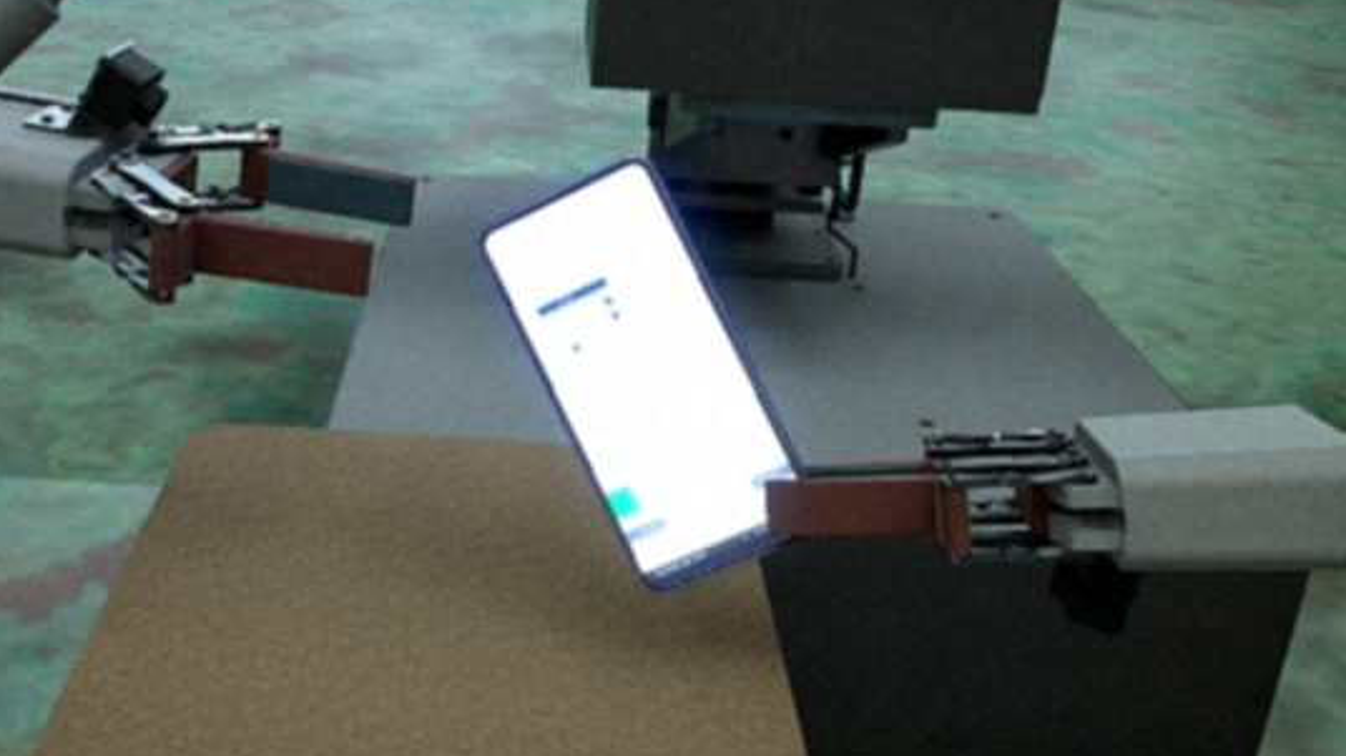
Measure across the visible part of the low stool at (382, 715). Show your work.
Physical size ≈ 29.0 cm
Endpoints: (50, 715), (795, 715)
Apparent size = 795 - 50 = 745 px
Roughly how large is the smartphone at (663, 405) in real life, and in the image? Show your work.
Physical size ≈ 16.5 cm
Endpoints: (558, 188), (740, 564)
Apparent size = √((740 - 558)² + (564 - 188)²) = 418 px
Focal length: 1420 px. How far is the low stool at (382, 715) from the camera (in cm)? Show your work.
Distance from the camera = focal length · physical size / apparent size = 1420 · 29.0 / 745 = 55.3 cm
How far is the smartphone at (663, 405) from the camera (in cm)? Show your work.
Distance from the camera = focal length · physical size / apparent size = 1420 · 16.5 / 418 = 56.1 cm
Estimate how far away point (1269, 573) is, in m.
0.776
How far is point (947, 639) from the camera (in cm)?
79.6
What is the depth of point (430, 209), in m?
1.212
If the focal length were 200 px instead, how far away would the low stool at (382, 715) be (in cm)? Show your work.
Distance from the camera = focal length · physical size / apparent size = 200 · 29.0 / 745 = 7.8 cm
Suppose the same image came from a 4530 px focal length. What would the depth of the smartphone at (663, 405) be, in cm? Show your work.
Distance from the camera = focal length · physical size / apparent size = 4530 · 16.5 / 418 = 178.8 cm
